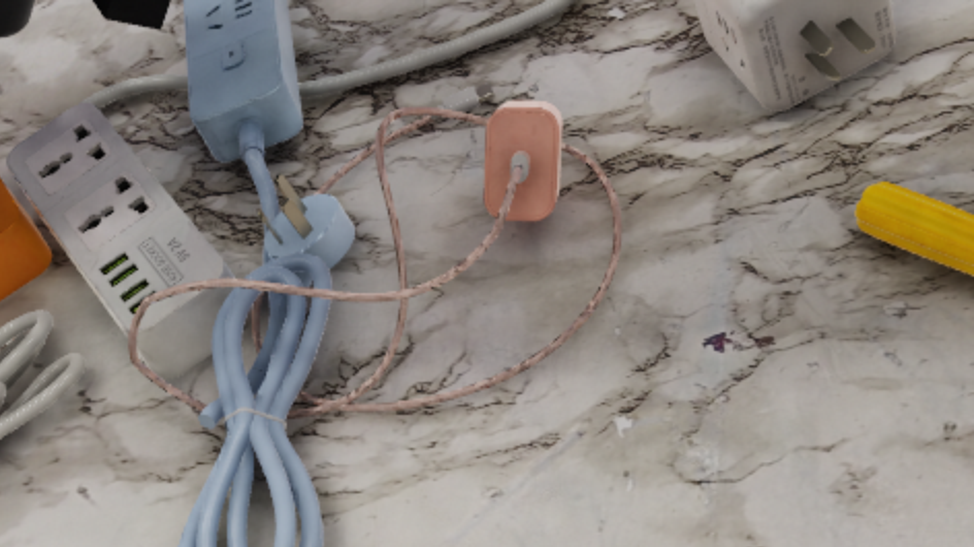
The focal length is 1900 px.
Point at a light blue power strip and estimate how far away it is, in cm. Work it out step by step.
Position in the image: (256, 44)
Endpoints: (187, 83), (297, 76)
Size in pixels = sqrt((297 - 187)^2 + (83 - 76)^2) = 110 px
True size ≈ 4.8 cm
Depth = focal length * true size / size in pixels = 1900 * 4.8 / 110 = 82.9 cm
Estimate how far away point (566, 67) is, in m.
0.804
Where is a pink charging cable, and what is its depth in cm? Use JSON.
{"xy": [455, 104], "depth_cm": 80.7}
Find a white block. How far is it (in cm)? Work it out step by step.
Position in the image: (100, 199)
Endpoints: (67, 253), (160, 186)
Size in pixels = sqrt((160 - 67)^2 + (253 - 186)^2) = 115 px
True size ≈ 4.9 cm
Depth = focal length * true size / size in pixels = 1900 * 4.9 / 115 = 81.0 cm
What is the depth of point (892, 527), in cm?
61.3
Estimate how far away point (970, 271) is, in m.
0.651
